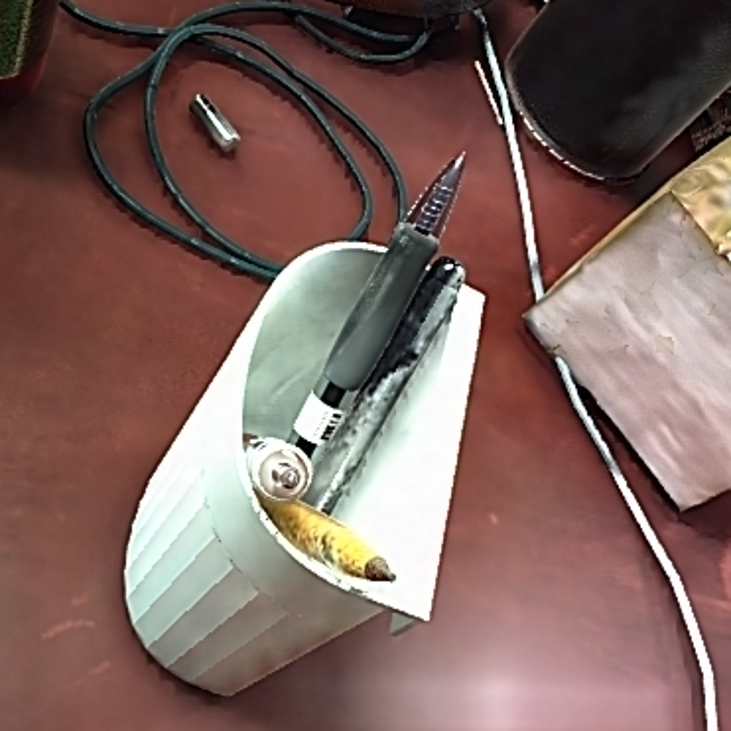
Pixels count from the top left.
Query: i need the depth for point (594,64)
Result: 41.4 cm
Query: Need depth of point (367,377) from the camera.
Result: 22.9 cm
Query: dist point (166,221) to point (594,64)?
Result: 19.4 cm
Query: Length of the straight line joining point (223,257) and point (36,255)?
Result: 6.2 cm
Query: does point (198,79) sit further than 20 cm away from the lens
Return a boolean.
Result: True
Query: Let me know the depth of point (36,255).
Result: 30.2 cm
